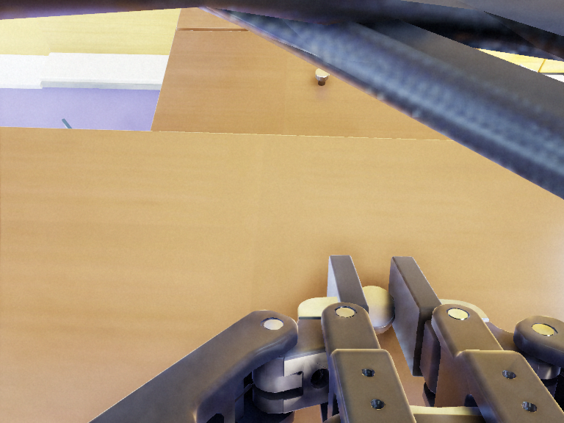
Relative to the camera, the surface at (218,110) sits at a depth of 52 cm.
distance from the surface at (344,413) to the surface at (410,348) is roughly 6 cm
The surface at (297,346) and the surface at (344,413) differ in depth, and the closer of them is the surface at (344,413).
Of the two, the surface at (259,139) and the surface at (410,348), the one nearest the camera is the surface at (410,348).
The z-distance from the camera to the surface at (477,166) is 21 cm.
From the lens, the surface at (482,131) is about 2 cm away.
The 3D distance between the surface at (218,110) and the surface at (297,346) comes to 43 cm.
